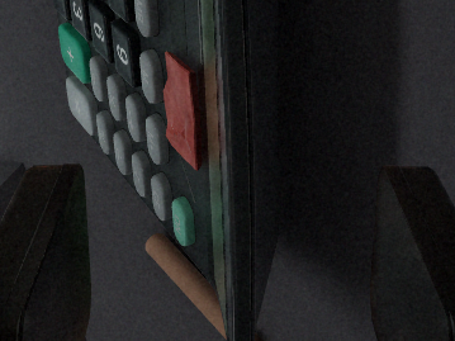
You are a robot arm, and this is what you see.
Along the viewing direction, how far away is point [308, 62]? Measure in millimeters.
The camera is 246 millimetres from point [308, 62].
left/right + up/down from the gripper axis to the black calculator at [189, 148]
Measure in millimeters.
It's 10 millimetres left and 42 millimetres down in the gripper's frame.
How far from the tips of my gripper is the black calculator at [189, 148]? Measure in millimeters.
Distance is 134 millimetres.
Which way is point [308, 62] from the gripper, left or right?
Right, that's it.
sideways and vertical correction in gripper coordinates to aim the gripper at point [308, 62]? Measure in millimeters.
The alignment correction needed for point [308, 62] in the gripper's own frame is 22 millimetres right and 18 millimetres down.
